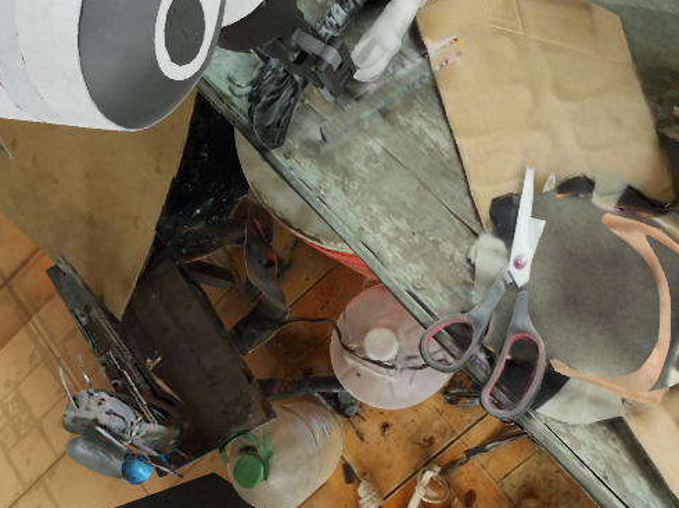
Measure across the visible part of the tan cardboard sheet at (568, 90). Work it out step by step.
Real span ≈ 13.8 cm
Edges: (452, 128), (634, 69)
Span in the image = √((634 − 452)² + (128 − 69)²) = 191 px
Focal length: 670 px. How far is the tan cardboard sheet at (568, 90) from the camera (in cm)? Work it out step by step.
Depth = focal length × real span / span in the image = 670 × 13.8 / 191 = 48.4 cm
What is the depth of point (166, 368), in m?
0.980
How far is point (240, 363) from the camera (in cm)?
95.9
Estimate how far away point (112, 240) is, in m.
0.959
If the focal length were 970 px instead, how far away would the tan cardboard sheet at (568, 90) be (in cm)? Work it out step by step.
Depth = focal length × real span / span in the image = 970 × 13.8 / 191 = 70.1 cm
